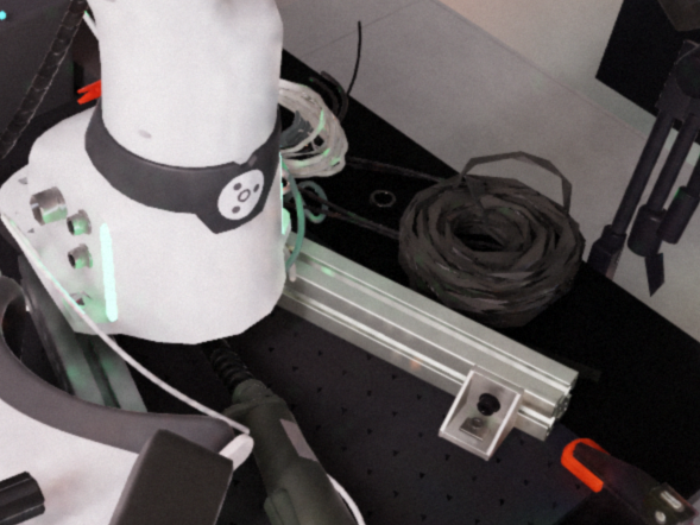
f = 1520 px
Operator: Camera-to-surface at column 269, row 97 range? In cm, please.
Robot: 93.2
Operator: If I'm looking through this camera, how far away is the surface at column 215, row 298? In cm, please.
Robot: 100.1
Operator: Give the 3D distance separating the surface at column 453, row 444 and the surface at column 297, row 187. In cm, please.
Robot: 27.0
